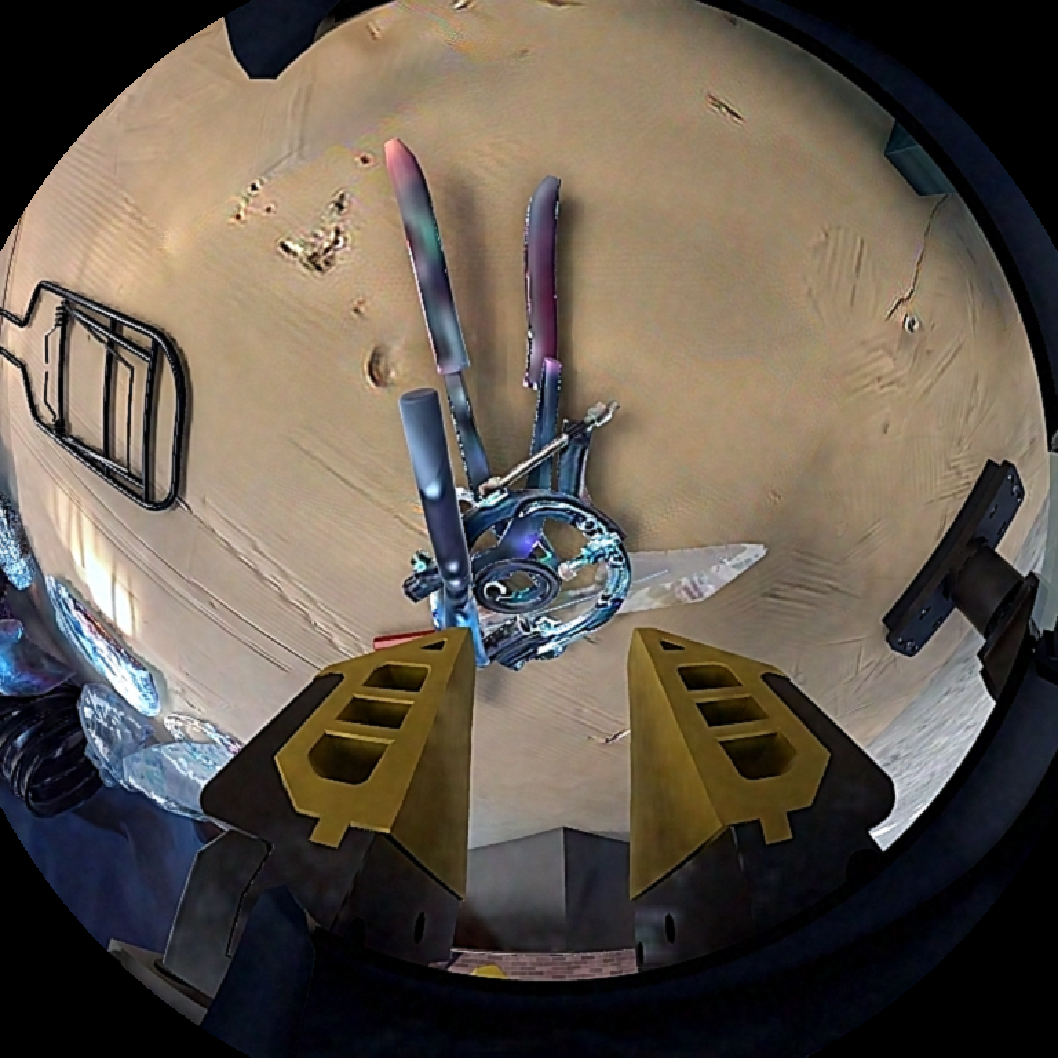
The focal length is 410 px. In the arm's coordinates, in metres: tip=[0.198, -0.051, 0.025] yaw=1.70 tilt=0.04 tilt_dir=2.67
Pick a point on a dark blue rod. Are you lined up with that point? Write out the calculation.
Dark blue rod: pixel (426, 436)
Going straight down, the gripper lands at: (545, 469)
Offset right in the image ≈ -0.046 m
Offset up in the image ≈ 0.027 m
Image right, in the arm's axes = (cos(yaw), sin(yaw)) = (cos(1.70), sin(1.70)) = (-0.129, 0.992)
Image up, in the arm's axes = (-sin(yaw), cos(yaw)) = (-0.992, -0.129)
Move = offset right × image right + offset up × image up = -0.046 × (-0.129, 0.992) + 0.027 × (-0.992, -0.129) = (-0.021, -0.049) m
Goal = tip + move = (0.198, -0.051) + (-0.021, -0.049) = (0.177, -0.100) m
Length of the move = √((-0.021)² + (-0.049)²) = 0.053 m
Lined up (within 0.02 m)? 0.053 ≥ 0.02, so no
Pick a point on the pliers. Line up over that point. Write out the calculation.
Pliers: pixel (458, 394)
Going straight down, the gripper lands at: (545, 469)
Offset right in the image ≈ -0.039 m
Offset up in the image ≈ 0.036 m
Image right, in the arm's axes = (cos(yaw), sin(yaw)) = (cos(1.70), sin(1.70)) = (-0.129, 0.992)
Image up, in the arm's axes = (-sin(yaw), cos(yaw)) = (-0.992, -0.129)
Move = offset right × image right + offset up × image up = -0.039 × (-0.129, 0.992) + 0.036 × (-0.992, -0.129) = (-0.031, -0.043) m
Goal = tip + move = (0.198, -0.051) + (-0.031, -0.043) = (0.167, -0.094) m
Length of the move = √((-0.031)² + (-0.043)²) = 0.053 m
Lined up before the move (within 0.02 m)? 0.053 ≥ 0.02, so no
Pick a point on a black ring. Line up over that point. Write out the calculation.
Black ring: pixel (480, 594)
Going straight down, the gripper lands at: (545, 469)
Offset right in the image ≈ -0.034 m
Offset up in the image ≈ -0.066 m
Image right, in the arm's axes = (cos(yaw), sin(yaw)) = (cos(1.70), sin(1.70)) = (-0.129, 0.992)
Image up, in the arm's axes = (-sin(yaw), cos(yaw)) = (-0.992, -0.129)
Move = offset right × image right + offset up × image up = -0.034 × (-0.129, 0.992) + (-0.066) × (-0.992, -0.129) = (0.070, -0.025) m
Goal = tip + move = (0.198, -0.051) + (0.070, -0.025) = (0.268, -0.076) m
Length of the move = √(0.070² + (-0.025)²) = 0.074 m
Lined up before the move (within 0.02 m)? 0.074 ≥ 0.02, so no
